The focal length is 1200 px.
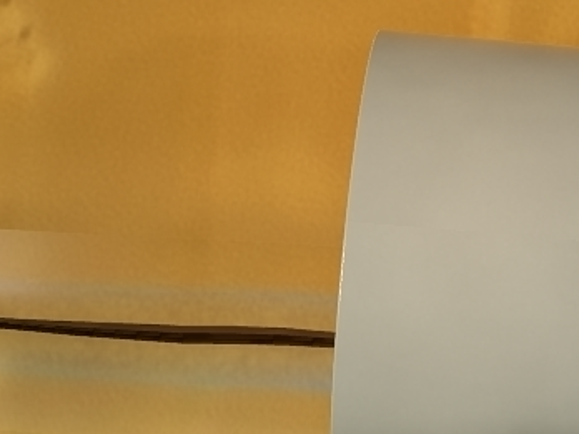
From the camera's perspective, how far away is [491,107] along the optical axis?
7.36 inches

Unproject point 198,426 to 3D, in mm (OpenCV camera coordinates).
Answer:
(-20, 47, 281)

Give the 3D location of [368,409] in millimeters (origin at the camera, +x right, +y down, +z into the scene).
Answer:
(12, 29, 184)

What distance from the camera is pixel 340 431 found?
0.614 feet

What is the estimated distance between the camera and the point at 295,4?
0.273 meters

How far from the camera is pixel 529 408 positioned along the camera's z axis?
7.08 inches

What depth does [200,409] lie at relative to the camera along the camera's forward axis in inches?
11.09

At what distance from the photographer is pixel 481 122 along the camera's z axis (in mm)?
185

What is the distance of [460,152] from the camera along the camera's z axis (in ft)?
0.598

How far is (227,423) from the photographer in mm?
281

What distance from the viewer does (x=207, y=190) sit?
27.8 centimetres
